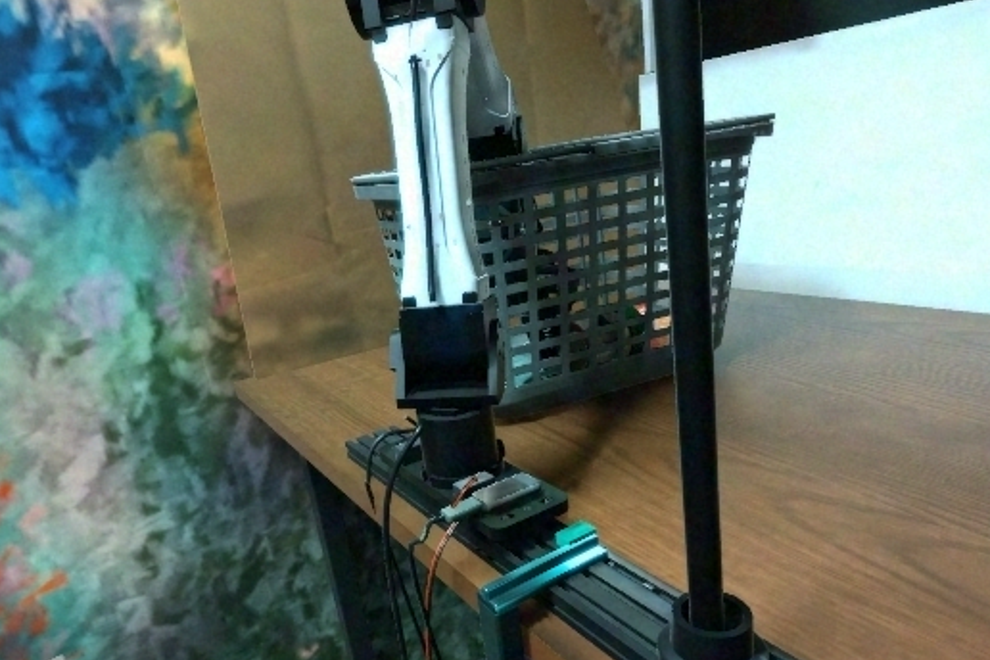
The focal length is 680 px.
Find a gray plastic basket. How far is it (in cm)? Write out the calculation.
Location: (553, 392)
Opposite edges: (563, 142), (588, 397)
Size in the image = sqrt((588 - 563)^2 + (397 - 142)^2) = 256 px
Physical size: about 28.0 cm
Distance from the camera = focal length * physical size / size in the image = 680 * 28.0 / 256 = 74.4 cm
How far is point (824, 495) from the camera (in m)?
0.537
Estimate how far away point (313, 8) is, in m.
0.991
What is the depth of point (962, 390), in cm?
67.8
